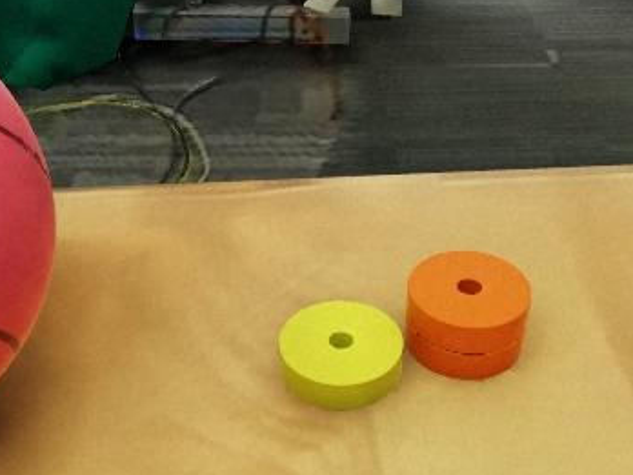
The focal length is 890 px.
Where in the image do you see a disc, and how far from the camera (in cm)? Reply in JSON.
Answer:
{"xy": [446, 312], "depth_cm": 25.0}

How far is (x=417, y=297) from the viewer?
256 millimetres

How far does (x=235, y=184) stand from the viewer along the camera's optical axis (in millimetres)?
346

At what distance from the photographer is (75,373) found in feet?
0.858

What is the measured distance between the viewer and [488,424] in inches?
9.59

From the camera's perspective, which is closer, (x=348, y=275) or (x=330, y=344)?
(x=330, y=344)

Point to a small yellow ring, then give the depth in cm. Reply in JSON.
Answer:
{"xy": [331, 348], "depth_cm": 25.4}

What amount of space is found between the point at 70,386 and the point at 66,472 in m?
0.032

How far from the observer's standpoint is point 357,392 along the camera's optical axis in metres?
0.244

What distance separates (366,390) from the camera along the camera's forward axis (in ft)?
0.804

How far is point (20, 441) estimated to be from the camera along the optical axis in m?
0.241

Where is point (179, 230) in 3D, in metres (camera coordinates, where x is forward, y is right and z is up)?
(0.321, -0.049, 0.003)

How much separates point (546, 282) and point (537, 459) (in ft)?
0.254

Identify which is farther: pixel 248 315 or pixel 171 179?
pixel 171 179

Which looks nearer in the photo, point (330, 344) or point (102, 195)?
point (330, 344)

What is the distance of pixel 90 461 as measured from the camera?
0.770 ft

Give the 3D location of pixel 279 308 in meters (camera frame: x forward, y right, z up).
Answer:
(0.285, -0.012, -0.023)

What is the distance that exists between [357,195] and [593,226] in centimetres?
8.8
